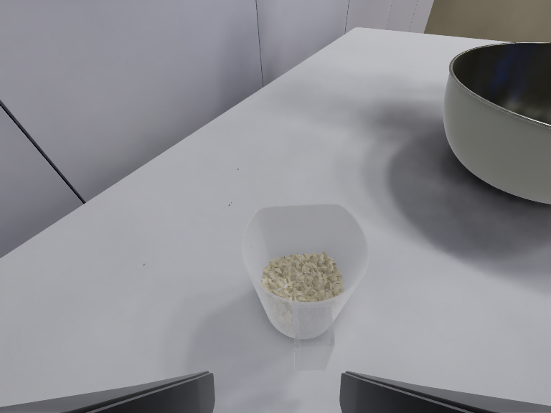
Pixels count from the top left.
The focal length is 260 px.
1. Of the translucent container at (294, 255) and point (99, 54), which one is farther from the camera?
Point (99, 54).
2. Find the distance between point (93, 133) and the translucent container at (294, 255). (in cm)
30cm.
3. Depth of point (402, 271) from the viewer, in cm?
21cm.
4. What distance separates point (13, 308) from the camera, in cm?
20cm.
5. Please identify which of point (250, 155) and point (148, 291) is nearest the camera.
Point (148, 291).
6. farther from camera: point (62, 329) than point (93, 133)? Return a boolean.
False
